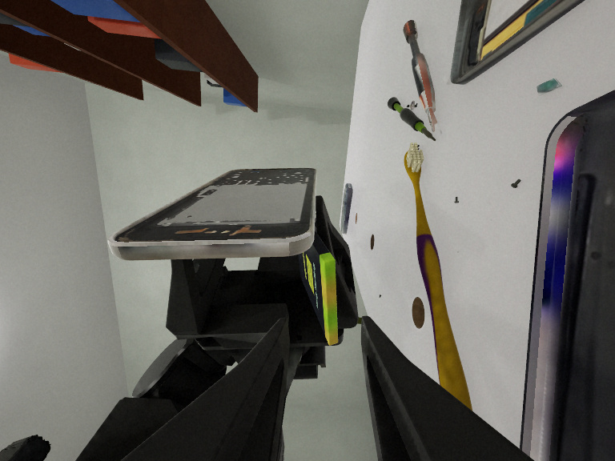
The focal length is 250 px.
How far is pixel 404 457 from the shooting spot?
0.235 ft

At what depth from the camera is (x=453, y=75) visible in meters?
0.145

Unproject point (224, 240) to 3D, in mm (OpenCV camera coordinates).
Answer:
(-27, 3, 84)

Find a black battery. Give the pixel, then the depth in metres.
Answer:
(311,274), 0.132 metres

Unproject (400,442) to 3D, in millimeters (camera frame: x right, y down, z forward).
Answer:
(29, 65, 74)

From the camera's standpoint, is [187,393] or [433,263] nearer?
[433,263]

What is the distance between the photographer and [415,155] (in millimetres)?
190

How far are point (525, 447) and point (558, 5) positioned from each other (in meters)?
0.150

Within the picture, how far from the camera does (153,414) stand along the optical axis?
15.50 inches

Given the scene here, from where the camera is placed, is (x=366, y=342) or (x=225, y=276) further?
(x=225, y=276)

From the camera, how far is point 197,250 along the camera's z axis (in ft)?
0.281

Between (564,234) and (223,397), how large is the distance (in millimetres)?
108

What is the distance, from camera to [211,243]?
8.4 cm

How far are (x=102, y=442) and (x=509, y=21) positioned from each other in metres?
0.589

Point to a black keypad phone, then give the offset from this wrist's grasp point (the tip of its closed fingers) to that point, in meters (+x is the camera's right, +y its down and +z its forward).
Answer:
(347,196), offset (0.088, -0.121, 0.473)

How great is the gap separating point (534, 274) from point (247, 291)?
0.597 ft

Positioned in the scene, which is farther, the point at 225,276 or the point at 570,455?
the point at 225,276

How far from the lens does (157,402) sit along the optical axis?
1.347 ft

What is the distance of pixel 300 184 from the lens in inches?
6.19
